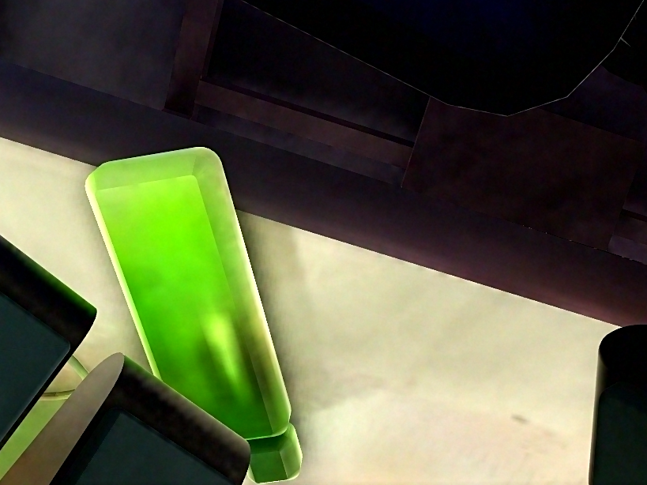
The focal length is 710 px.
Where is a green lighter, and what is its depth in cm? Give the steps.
Location: (150, 210)
Opposite edges: (139, 337), (261, 303)
Size in the image = sqrt((261 - 139)**2 + (337 - 303)**2) = 127 px
Real size ~ 2.6 cm
Distance from the camera = focal length * real size / size in the image = 710 * 2.6 / 127 = 14.5 cm
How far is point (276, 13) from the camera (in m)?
0.26
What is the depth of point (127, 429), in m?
0.09
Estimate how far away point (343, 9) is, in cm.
25.7
